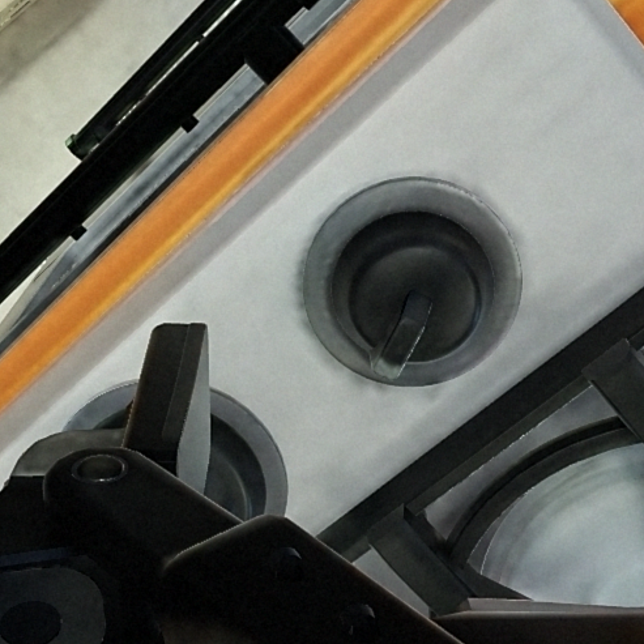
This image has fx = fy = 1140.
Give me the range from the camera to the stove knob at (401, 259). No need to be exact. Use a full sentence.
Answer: The stove knob at (401, 259) lies at roughly 25cm from the camera.
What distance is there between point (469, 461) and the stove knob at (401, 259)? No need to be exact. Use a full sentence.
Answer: A string stretched from point (469, 461) to the stove knob at (401, 259) would measure 5cm.
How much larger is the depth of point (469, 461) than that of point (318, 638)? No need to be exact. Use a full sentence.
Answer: From the viewpoint, point (469, 461) is farther than point (318, 638) by approximately 18cm.
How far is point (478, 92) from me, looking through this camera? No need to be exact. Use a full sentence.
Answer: Point (478, 92) appears at a camera distance of 25cm.
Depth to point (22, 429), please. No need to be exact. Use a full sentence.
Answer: The photo places point (22, 429) at a depth of 28cm.
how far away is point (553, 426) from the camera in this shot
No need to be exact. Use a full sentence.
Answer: Point (553, 426) lies at roughly 28cm from the camera.
